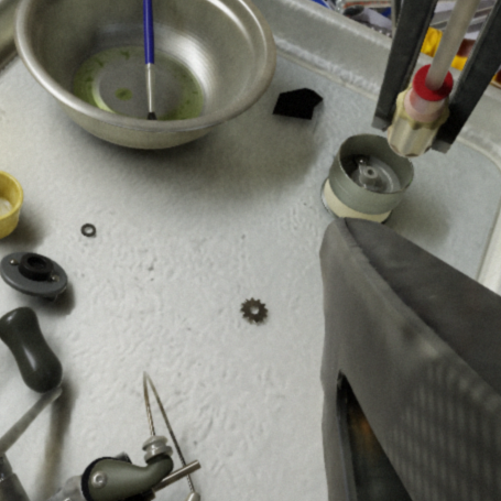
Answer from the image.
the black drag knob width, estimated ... 3.0 centimetres.
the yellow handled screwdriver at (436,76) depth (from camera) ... 19.1 centimetres.
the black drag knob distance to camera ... 36.2 centimetres.
